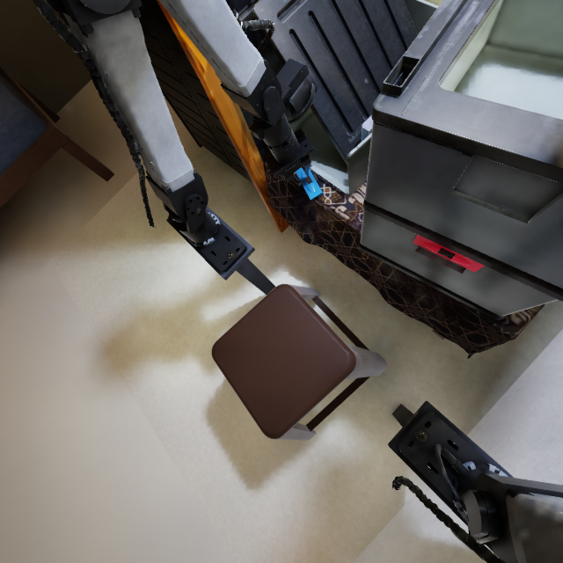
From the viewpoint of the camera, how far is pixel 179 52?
2.343 ft

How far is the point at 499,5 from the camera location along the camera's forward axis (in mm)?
409

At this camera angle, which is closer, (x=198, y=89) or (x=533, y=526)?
(x=533, y=526)

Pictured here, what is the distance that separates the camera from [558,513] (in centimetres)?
18.5

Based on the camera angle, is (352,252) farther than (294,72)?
Yes

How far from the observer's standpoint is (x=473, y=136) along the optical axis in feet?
0.794

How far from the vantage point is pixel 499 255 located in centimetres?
35.5

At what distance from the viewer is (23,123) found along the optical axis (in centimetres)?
115.3

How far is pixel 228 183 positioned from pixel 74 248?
0.910 metres

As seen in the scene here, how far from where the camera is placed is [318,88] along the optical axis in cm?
57.6

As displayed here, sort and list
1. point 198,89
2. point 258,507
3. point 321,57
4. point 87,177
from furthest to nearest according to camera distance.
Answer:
point 87,177 > point 258,507 > point 198,89 > point 321,57

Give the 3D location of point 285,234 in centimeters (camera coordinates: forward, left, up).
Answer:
(114.8, -1.7, 20.1)

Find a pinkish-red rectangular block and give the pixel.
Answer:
(432, 245)

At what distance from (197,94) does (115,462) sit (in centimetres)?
136.7

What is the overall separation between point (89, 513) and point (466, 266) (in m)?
1.481

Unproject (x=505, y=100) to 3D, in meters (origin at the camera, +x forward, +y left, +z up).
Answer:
(0.427, -0.356, 0.287)

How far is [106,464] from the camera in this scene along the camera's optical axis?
3.456 feet

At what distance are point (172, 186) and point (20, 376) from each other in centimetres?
151.5
